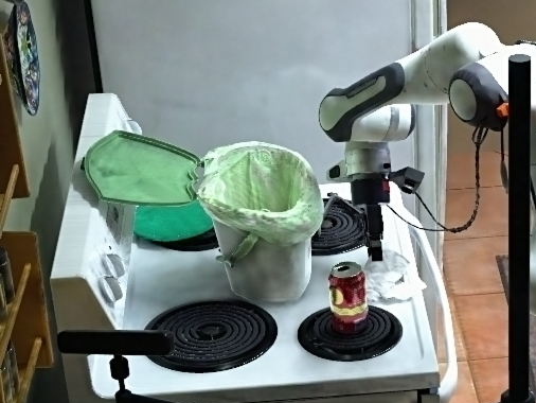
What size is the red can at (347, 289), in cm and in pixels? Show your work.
Physical size ≈ 12.9 cm
Edges: (345, 262), (351, 333)
Size in the image = sqrt((351 - 345)^2 + (333 - 262)^2) = 71 px
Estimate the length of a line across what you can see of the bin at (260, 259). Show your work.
Physical size ≈ 41.5 cm
Edges: (140, 134), (311, 254)
Size in the image = sqrt((311 - 140)^2 + (254 - 134)^2) = 209 px
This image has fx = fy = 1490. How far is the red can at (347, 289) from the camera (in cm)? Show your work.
Depth = focal length * physical size / size in the image = 1490 * 12.9 / 71 = 270.7 cm
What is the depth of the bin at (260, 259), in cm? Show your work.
Depth = focal length * physical size / size in the image = 1490 * 41.5 / 209 = 295.9 cm
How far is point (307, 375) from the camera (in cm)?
258.9
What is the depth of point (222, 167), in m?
2.87
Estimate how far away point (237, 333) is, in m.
2.70
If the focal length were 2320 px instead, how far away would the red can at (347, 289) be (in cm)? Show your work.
Depth = focal length * physical size / size in the image = 2320 * 12.9 / 71 = 421.5 cm
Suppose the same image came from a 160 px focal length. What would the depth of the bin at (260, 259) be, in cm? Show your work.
Depth = focal length * physical size / size in the image = 160 * 41.5 / 209 = 31.8 cm
